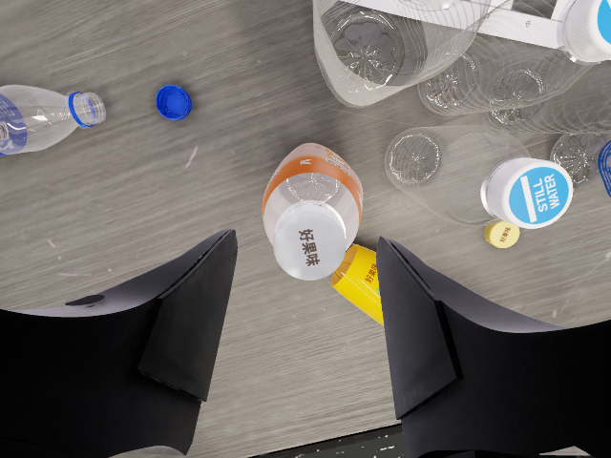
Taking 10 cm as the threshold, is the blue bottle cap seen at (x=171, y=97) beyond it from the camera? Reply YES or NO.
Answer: YES
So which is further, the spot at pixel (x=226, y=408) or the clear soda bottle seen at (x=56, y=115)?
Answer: the spot at pixel (x=226, y=408)
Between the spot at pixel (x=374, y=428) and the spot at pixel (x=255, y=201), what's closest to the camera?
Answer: the spot at pixel (x=255, y=201)
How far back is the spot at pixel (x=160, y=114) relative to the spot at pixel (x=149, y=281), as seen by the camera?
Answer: 25.6 cm
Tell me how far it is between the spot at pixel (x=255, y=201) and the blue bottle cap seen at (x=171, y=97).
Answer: 12.7 cm
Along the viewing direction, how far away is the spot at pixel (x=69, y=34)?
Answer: 32.9 cm
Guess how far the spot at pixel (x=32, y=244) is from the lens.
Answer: 38.6 cm
